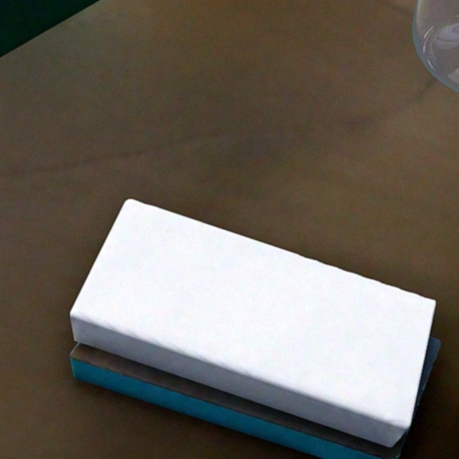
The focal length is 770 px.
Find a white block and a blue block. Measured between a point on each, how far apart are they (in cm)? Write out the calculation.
White block: pixel (336, 361), depth ≈ 22.7 cm
Blue block: pixel (114, 376), depth ≈ 24.3 cm
Gap in the image plane ≈ 6.8 cm
Depth gap = 24.3 - 22.7 = 1.6 cm
Total distance = sqrt(gap in the image plane^2 + depth gap^2) = sqrt(6.8^2 + 1.6^2) = 7.0 cm
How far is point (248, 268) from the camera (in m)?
0.242
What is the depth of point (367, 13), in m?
0.368
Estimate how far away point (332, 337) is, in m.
0.232
